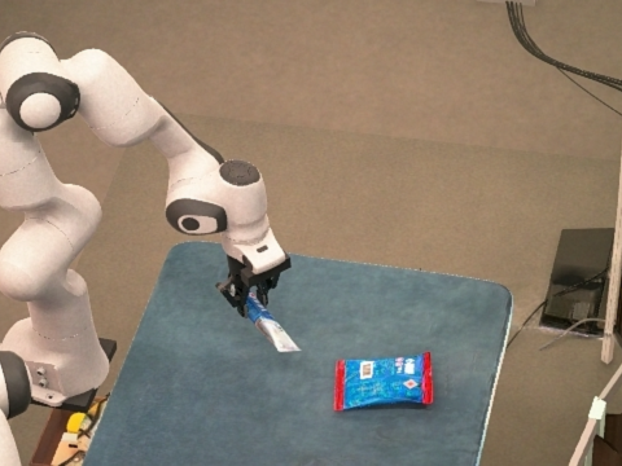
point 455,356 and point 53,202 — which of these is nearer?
point 53,202

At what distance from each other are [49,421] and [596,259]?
1.492 meters

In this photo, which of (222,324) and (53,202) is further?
(222,324)

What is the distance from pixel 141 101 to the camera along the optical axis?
3623mm

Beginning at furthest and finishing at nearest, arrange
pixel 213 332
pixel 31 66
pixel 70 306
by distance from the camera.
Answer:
1. pixel 213 332
2. pixel 70 306
3. pixel 31 66

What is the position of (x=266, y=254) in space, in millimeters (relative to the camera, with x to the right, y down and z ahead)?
(-80, 38, 3794)

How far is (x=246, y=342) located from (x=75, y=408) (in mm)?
351

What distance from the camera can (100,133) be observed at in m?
3.629

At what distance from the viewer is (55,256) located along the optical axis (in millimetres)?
3699

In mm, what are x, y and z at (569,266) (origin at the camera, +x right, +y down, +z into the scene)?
(626, 80, 5157)

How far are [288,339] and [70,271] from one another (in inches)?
16.41

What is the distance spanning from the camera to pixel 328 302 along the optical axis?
4.106 m

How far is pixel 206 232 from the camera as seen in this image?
3.767m

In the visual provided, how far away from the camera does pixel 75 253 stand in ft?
12.312

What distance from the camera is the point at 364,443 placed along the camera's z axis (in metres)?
3.847

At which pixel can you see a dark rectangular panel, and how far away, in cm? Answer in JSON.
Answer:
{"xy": [586, 253], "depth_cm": 518.6}

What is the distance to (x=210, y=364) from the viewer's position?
157.63 inches

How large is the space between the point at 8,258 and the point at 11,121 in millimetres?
252
